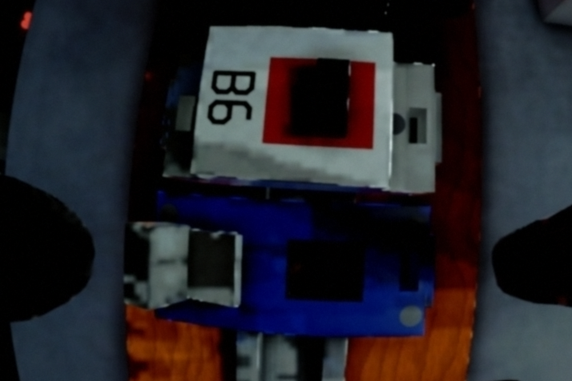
How far into the scene is the white boxy module, counting from the camera?
=> 85 millimetres
Would a ruler show the white boxy module as wider than 70 millimetres?
=> No
Please, the length of the white boxy module?
=> 77 millimetres
